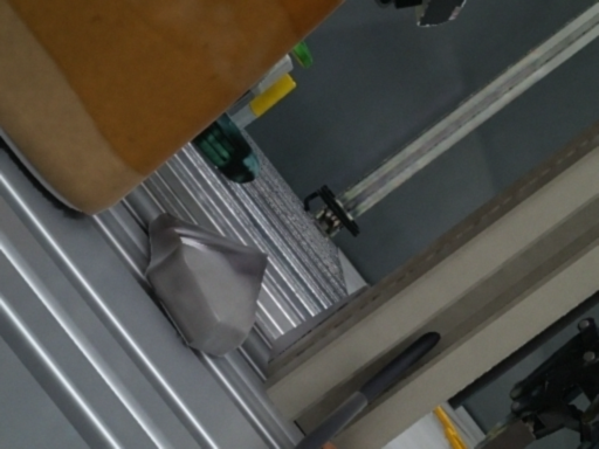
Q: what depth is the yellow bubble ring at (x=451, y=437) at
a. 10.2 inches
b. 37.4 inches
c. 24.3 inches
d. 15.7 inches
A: c
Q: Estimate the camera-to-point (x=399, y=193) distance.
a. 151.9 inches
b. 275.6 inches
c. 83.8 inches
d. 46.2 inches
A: d
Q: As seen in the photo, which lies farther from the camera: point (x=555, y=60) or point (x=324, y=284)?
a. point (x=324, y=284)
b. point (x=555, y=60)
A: b
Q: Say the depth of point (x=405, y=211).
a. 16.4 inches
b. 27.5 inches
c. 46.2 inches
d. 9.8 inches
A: c
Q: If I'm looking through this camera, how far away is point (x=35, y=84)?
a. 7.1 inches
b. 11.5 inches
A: a
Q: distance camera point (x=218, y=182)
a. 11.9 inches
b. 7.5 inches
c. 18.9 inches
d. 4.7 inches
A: c
